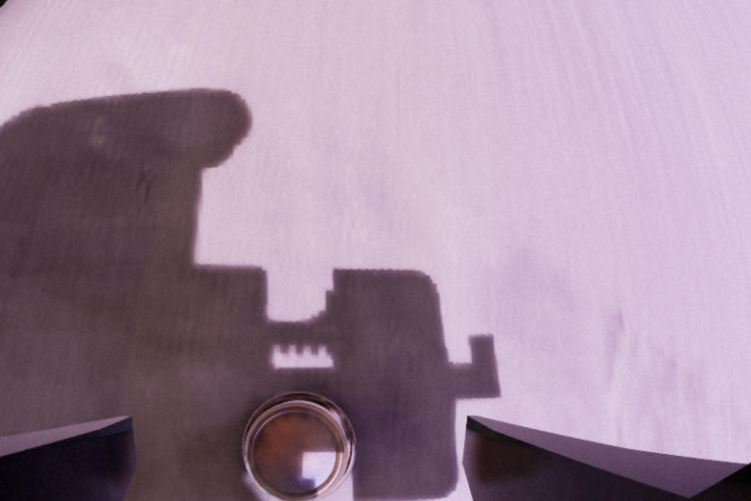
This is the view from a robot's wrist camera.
To line up with the spot at (725, 324), the gripper must shift right.
The gripper's remaining advance to be level with the brown coffee capsule at (282, 452) is 1.2 cm.
The spot at (424, 131) is positioned to the gripper's right.
On the wrist cam picture, the brown coffee capsule at (282, 452) is away from where the fingers aim, vertically, by 0.6 cm down.
